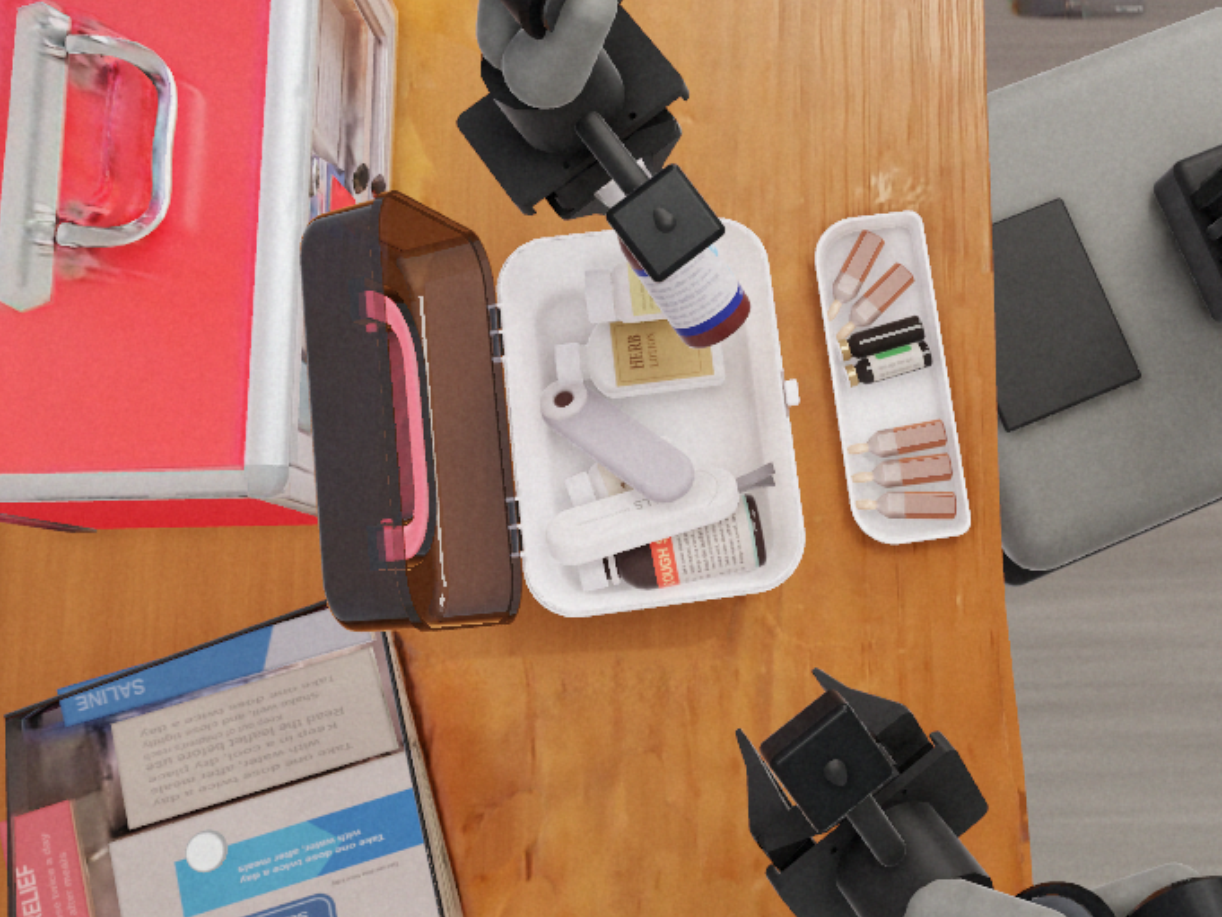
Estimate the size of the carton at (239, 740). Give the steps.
Actual size ~ 14.5 cm
Edges: (120, 776), (385, 697)
Apparent size = sqrt((385 - 120)**2 + (776 - 697)**2) = 277 px
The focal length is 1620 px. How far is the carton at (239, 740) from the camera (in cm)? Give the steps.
Depth = focal length * actual size / apparent size = 1620 * 14.5 / 277 = 84.8 cm
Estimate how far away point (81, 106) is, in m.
0.807
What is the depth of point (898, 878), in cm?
71.1
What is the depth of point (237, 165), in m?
0.806
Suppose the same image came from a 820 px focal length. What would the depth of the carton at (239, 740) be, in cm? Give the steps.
Depth = focal length * actual size / apparent size = 820 * 14.5 / 277 = 42.9 cm
